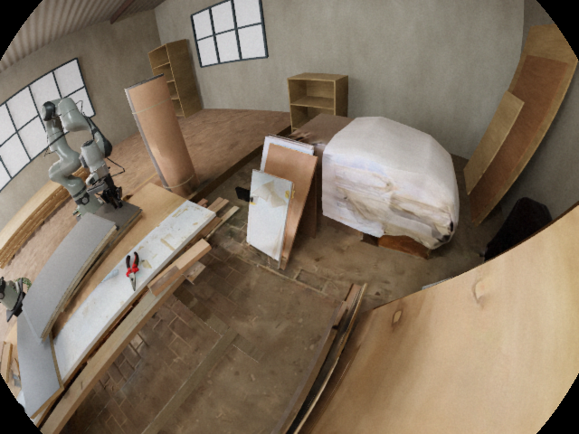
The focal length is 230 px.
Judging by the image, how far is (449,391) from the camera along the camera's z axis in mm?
386

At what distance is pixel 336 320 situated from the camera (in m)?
1.112

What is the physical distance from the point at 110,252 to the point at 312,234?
137.4cm

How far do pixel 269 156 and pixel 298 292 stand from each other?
90.3 centimetres

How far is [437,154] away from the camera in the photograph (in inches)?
45.80

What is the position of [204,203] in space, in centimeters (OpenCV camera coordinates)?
(-83.5, -12.9, 213.0)

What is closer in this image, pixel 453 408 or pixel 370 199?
pixel 453 408

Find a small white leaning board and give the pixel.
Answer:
[274, 196]

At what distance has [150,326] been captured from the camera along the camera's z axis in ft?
4.204

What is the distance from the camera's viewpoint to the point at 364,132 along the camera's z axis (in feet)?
4.138

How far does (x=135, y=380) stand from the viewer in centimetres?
98.0

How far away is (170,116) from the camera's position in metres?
1.658

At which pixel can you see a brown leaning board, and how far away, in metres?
(279,165), 1.371 metres

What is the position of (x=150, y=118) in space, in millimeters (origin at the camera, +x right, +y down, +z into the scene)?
(-1162, -821, 1528)

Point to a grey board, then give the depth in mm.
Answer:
(47, 299), 485 mm

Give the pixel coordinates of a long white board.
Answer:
(156, 255)

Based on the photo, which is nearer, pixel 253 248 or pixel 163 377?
pixel 163 377

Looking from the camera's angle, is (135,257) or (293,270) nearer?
(135,257)

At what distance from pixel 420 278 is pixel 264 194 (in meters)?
1.251

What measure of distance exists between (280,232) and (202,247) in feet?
2.425

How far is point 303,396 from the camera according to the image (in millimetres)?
835
